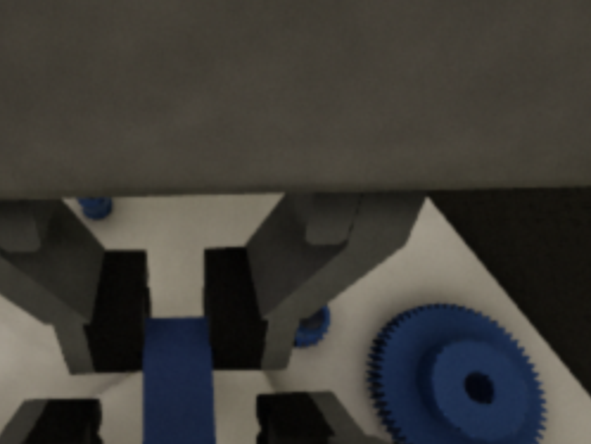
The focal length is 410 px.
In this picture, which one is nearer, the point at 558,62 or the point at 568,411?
the point at 558,62

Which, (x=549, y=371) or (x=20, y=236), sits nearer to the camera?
(x=20, y=236)

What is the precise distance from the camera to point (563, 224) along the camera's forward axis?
24.0cm

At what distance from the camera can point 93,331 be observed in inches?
2.37

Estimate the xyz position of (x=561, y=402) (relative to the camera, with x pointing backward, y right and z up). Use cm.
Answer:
(-20.0, 9.6, -7.1)

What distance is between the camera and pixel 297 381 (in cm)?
17.2

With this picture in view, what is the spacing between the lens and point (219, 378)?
15.1 centimetres

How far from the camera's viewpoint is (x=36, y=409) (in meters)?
0.065

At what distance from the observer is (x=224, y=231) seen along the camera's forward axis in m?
0.184

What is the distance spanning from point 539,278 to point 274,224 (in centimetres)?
18.7

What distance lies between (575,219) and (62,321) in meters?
0.245

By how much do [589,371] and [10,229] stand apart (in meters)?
0.237

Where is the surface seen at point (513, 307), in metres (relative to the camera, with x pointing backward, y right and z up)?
(-0.209, 0.084, -0.036)

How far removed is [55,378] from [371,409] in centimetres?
12.6

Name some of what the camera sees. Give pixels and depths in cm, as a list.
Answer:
- blue rectangular block (181, 352): 6.9 cm

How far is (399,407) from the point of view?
170 millimetres

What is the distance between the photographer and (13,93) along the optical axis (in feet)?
0.090
